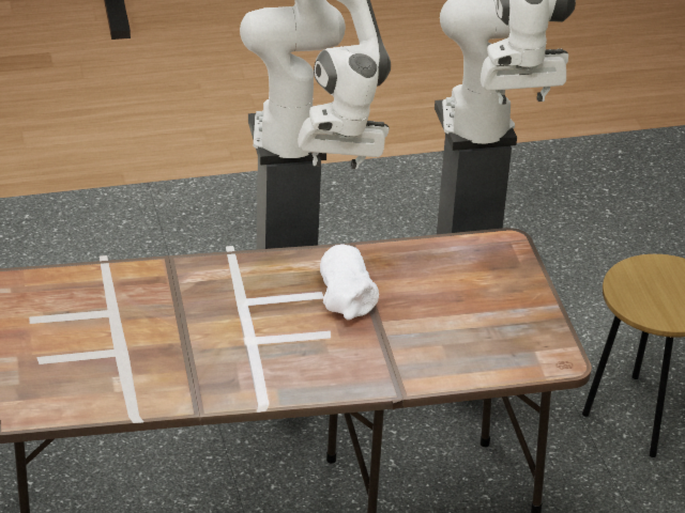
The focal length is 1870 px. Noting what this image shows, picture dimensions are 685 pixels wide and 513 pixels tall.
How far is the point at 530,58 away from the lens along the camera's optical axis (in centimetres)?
430.2

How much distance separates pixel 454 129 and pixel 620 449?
103.5 cm

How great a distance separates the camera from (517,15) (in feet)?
13.947

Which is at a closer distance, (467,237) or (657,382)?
(467,237)

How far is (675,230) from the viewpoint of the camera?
5.984 metres

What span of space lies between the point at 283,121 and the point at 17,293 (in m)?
0.785

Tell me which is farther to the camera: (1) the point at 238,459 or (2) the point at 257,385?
(1) the point at 238,459

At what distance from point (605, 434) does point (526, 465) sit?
268 millimetres

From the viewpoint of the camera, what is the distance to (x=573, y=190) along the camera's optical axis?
6.139 meters

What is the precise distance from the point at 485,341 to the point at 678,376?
120.9 cm

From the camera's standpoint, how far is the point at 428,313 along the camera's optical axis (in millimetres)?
4459

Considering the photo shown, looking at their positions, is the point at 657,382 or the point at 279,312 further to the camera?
the point at 657,382

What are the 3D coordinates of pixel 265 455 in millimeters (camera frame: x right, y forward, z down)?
(-207, 5066, 541)

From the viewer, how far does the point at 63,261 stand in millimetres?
5723

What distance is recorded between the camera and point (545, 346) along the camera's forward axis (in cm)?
437.8

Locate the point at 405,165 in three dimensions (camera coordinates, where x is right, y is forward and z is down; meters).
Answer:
(0.208, 6.220, -0.305)

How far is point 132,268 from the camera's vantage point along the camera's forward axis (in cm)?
455.3

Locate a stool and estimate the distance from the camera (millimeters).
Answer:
(643, 308), 4931 millimeters
